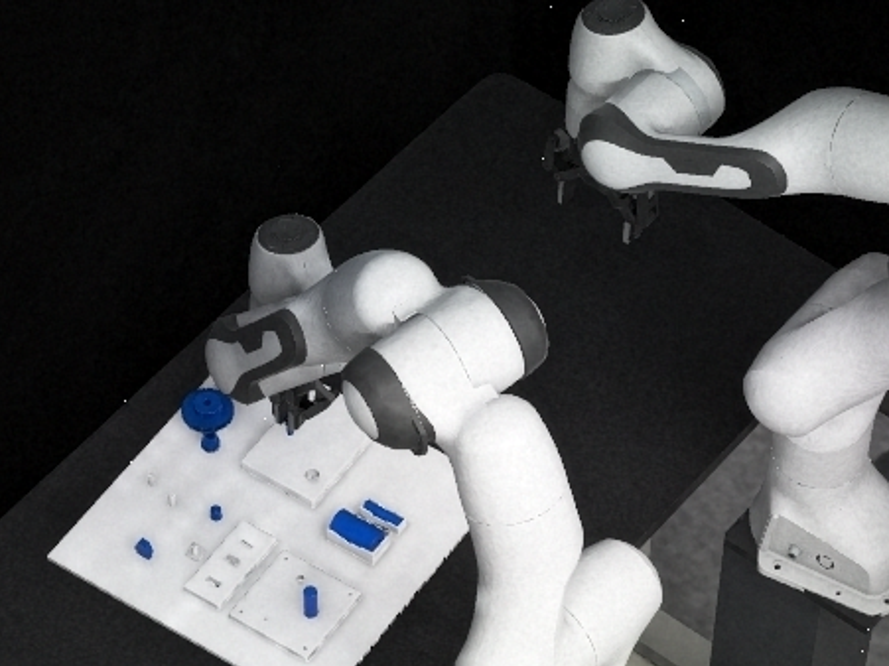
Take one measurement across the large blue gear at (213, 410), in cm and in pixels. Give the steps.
Physical span ≈ 6.4 cm
Edges: (181, 410), (234, 410)
Apparent span = 234 - 181 = 53 px
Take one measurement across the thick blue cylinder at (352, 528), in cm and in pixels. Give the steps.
Physical span ≈ 6.2 cm
Edges: (333, 518), (380, 543)
Apparent span = √((380 - 333)² + (543 - 518)²) = 53 px
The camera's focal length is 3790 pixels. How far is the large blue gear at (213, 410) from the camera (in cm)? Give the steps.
Depth = focal length × physical span / apparent span = 3790 × 6.4 / 53 = 457.7 cm
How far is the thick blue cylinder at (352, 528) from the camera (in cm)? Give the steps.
Depth = focal length × physical span / apparent span = 3790 × 6.2 / 53 = 443.4 cm
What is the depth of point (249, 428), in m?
4.52
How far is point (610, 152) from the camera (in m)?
4.01
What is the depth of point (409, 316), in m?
3.82
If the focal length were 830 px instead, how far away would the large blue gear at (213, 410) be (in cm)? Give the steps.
Depth = focal length × physical span / apparent span = 830 × 6.4 / 53 = 100.2 cm
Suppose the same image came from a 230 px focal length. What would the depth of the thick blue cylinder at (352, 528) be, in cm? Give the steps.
Depth = focal length × physical span / apparent span = 230 × 6.2 / 53 = 26.9 cm
